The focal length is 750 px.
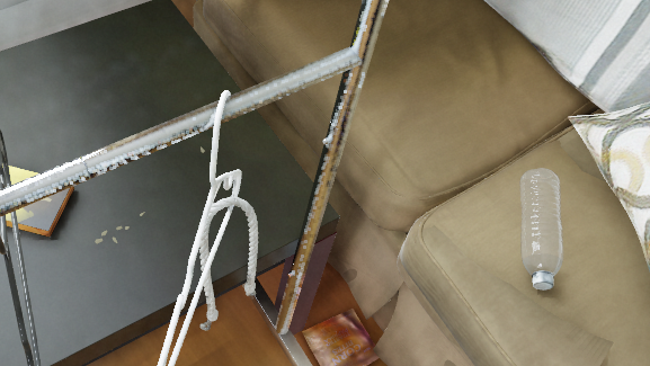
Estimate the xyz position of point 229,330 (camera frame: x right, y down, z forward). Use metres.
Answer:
(-0.195, 0.300, 1.507)

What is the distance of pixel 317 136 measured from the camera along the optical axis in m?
1.330

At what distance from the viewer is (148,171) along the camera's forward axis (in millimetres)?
1153

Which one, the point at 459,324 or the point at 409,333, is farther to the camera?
the point at 409,333

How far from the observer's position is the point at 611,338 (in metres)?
1.130

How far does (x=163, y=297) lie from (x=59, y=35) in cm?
54.0

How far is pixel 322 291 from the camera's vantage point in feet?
5.226

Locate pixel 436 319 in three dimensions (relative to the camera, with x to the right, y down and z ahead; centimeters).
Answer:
(17.9, 22.0, 121.5)

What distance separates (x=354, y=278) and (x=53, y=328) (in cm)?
69.4

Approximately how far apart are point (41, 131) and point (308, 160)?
495 millimetres

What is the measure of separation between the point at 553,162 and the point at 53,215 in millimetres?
819

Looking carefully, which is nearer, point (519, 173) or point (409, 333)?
point (519, 173)

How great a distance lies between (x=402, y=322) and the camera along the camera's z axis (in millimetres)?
1407

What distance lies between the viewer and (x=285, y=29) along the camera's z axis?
139.1 centimetres

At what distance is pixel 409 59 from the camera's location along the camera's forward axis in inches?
53.94

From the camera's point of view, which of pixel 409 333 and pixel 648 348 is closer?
pixel 648 348

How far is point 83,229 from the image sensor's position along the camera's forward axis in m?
1.078
